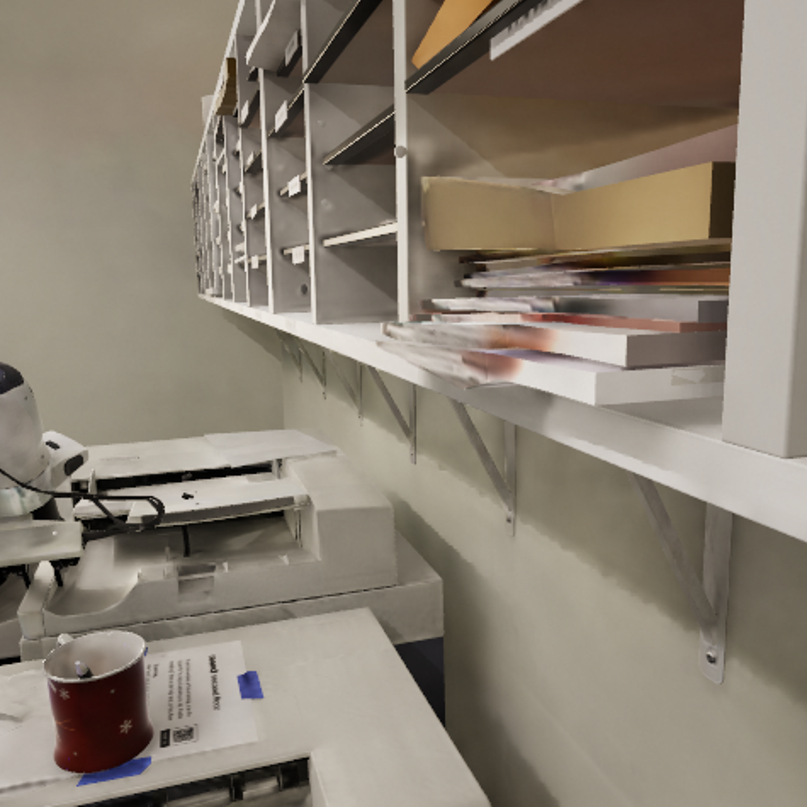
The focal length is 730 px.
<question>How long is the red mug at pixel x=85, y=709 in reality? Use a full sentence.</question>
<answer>The overall length of the red mug at pixel x=85, y=709 works out to 12.8cm.</answer>
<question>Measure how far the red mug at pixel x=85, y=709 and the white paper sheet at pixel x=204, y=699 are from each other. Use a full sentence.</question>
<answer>Measured point to point, the red mug at pixel x=85, y=709 and the white paper sheet at pixel x=204, y=699 are 15.1cm apart.</answer>
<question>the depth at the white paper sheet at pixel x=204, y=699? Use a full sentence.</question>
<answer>The camera is separated from the white paper sheet at pixel x=204, y=699 by 77.9cm.</answer>
